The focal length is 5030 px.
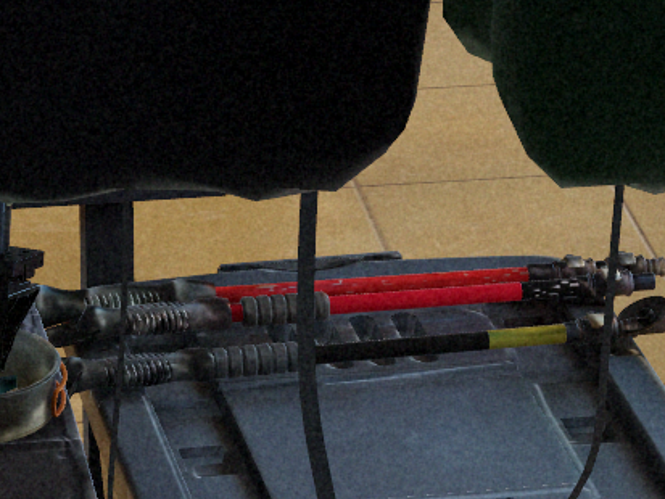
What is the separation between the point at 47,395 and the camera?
13.465 feet

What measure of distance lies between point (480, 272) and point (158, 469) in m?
0.464

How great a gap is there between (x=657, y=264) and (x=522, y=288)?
138 mm

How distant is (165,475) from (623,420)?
16.53 inches

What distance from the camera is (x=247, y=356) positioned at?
4347mm

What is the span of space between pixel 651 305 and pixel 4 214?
26.12 inches

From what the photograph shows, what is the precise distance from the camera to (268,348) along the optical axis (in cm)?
435.5

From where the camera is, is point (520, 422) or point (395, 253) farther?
point (395, 253)

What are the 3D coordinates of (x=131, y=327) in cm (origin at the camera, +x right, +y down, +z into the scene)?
(-17.7, 6.9, 441.9)

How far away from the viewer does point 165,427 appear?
4.324 metres

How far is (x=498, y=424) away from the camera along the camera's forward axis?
14.147 feet

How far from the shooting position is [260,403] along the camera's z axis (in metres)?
4.347

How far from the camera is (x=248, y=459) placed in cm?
425.3

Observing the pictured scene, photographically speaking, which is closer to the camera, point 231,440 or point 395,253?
point 231,440

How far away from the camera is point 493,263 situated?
15.085 feet

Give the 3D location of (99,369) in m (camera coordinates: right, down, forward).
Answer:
(-0.201, 0.103, 4.320)
